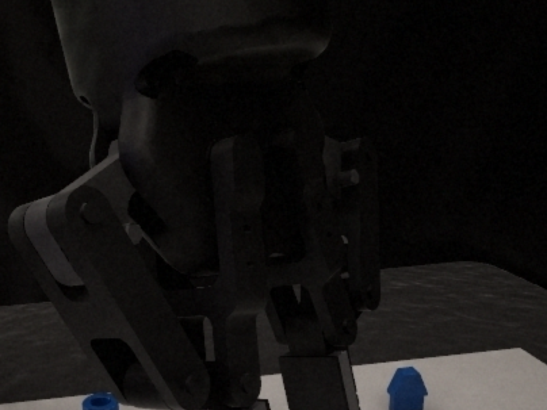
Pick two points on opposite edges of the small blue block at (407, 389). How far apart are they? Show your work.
Physical size ≈ 2.1 cm
Edges: (387, 392), (426, 388)
Size in pixels = √((426 - 387)² + (392 - 388)²) = 39 px
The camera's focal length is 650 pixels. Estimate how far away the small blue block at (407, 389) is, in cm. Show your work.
Distance = focal length · physical size / size in pixels = 650 · 2.1 / 39 = 35.0 cm
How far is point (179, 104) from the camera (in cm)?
16.2
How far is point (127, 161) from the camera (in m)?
0.153
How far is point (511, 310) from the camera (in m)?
0.519
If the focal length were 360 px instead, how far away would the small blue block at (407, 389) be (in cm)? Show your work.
Distance = focal length · physical size / size in pixels = 360 · 2.1 / 39 = 19.4 cm
